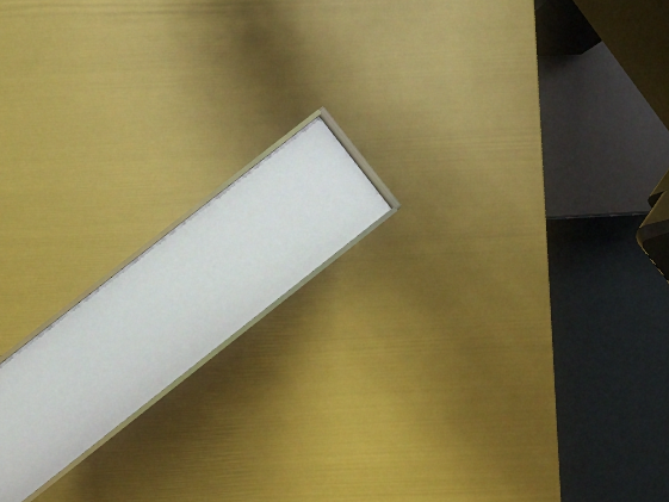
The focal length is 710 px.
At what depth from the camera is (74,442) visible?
0.21m

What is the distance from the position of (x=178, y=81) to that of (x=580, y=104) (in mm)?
712

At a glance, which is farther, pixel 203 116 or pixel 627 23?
pixel 203 116

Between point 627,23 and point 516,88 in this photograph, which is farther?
point 516,88

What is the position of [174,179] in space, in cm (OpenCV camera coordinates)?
(-10.7, -4.8, 47.3)

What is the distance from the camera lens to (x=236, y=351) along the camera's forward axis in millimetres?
477

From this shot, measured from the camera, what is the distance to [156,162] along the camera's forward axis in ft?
1.55

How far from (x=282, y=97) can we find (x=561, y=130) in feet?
2.12

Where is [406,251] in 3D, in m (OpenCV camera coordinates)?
(0.049, 0.000, 0.484)

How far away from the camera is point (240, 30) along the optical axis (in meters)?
0.47

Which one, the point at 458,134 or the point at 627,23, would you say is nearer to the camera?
the point at 627,23

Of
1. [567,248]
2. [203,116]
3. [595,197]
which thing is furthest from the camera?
[567,248]

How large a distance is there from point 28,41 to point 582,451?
1137 millimetres

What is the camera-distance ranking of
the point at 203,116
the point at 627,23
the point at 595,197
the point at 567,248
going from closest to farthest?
the point at 627,23 < the point at 203,116 < the point at 595,197 < the point at 567,248

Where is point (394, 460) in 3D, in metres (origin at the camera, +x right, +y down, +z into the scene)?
(0.041, 0.143, 0.485)

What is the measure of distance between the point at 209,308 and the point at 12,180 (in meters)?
0.32

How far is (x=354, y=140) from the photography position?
48.0cm

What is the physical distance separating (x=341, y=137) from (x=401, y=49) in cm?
29.2

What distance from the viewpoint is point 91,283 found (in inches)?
18.53

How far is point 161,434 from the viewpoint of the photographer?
1.558 ft

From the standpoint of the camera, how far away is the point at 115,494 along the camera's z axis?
0.47 m

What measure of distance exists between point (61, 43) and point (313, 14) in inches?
6.60

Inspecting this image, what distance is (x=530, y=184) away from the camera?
48.8cm
